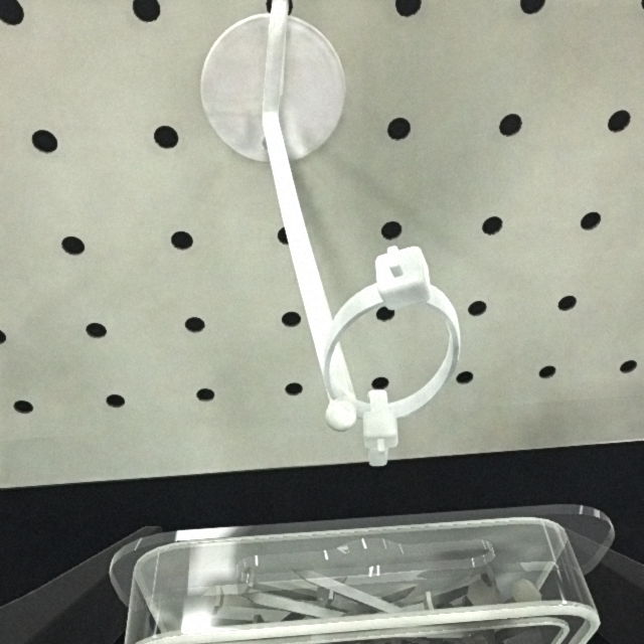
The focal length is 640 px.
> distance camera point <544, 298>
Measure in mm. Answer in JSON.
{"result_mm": 199}
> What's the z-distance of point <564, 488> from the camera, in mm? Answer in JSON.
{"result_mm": 353}
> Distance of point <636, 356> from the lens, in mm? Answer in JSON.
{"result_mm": 219}
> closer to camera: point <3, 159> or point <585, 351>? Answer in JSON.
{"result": "point <3, 159>"}
